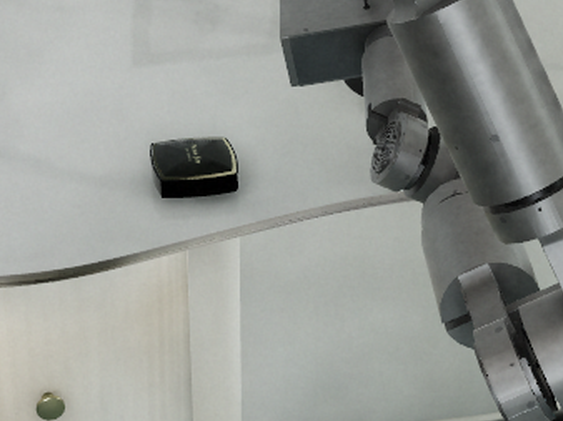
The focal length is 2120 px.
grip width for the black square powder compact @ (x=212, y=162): 0.07 metres.
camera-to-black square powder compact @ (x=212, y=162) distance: 1.71 metres.
